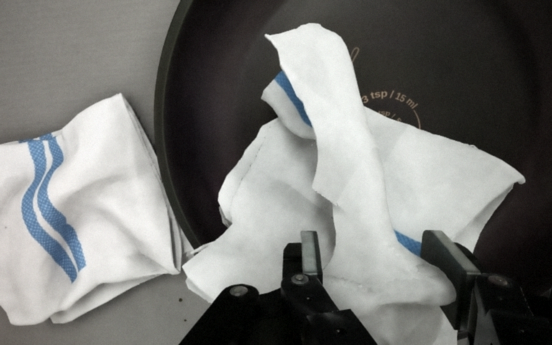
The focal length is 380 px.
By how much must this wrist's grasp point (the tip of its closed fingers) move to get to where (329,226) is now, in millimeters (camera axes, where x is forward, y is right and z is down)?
(38, -11, -4)

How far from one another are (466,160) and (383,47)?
11.5 centimetres

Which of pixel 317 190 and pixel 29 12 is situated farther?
pixel 29 12

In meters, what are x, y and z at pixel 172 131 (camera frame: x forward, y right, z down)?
(0.248, -0.067, -0.027)

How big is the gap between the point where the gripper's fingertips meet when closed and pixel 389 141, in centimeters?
7.4

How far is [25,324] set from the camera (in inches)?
11.78

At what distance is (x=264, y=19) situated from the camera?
267mm

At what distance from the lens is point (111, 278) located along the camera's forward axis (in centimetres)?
29.7

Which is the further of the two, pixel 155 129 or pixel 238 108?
pixel 238 108

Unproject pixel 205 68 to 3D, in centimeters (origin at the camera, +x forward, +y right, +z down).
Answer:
(26.5, -4.9, -7.2)

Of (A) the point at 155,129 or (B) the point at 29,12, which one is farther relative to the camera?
(B) the point at 29,12

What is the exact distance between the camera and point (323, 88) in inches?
6.19

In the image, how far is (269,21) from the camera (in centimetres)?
26.8

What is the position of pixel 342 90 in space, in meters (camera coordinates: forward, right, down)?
(0.161, 0.028, -0.035)

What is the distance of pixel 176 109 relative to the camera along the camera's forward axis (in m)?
0.25

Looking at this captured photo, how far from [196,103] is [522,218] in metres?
0.26

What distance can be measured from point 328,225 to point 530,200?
0.19 m

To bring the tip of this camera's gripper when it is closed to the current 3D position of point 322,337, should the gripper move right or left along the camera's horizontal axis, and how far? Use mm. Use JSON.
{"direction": "left", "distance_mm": 28}

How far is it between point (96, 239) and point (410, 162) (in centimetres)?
24.1

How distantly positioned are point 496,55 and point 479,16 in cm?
3.0

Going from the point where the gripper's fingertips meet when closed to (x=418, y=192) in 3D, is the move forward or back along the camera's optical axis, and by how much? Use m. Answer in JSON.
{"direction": "forward", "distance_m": 0.035}

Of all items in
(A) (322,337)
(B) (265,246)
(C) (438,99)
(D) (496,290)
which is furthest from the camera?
(C) (438,99)

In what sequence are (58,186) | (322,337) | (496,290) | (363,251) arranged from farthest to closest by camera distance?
1. (58,186)
2. (363,251)
3. (496,290)
4. (322,337)

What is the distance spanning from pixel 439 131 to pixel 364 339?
0.774 ft

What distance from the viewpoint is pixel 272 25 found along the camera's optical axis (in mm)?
268

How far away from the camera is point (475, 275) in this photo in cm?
12.3

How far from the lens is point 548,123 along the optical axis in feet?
0.93
